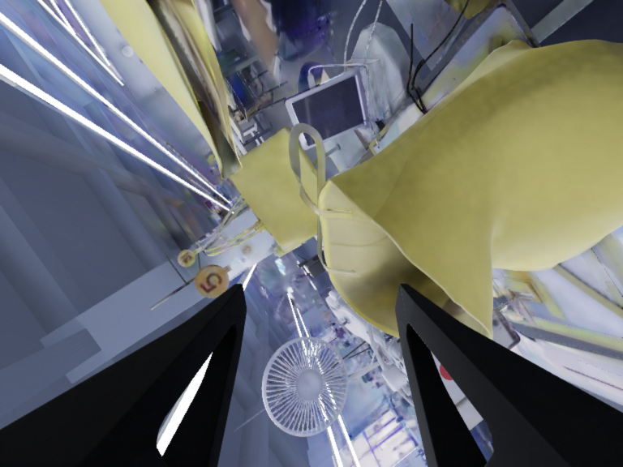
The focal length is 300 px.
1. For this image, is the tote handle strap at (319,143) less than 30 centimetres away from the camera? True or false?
False.
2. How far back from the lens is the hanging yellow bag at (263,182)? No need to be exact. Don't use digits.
One hundred thirteen centimetres.
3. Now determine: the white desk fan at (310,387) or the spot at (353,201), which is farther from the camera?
The white desk fan at (310,387).
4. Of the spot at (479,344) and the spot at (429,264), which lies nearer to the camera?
The spot at (479,344).
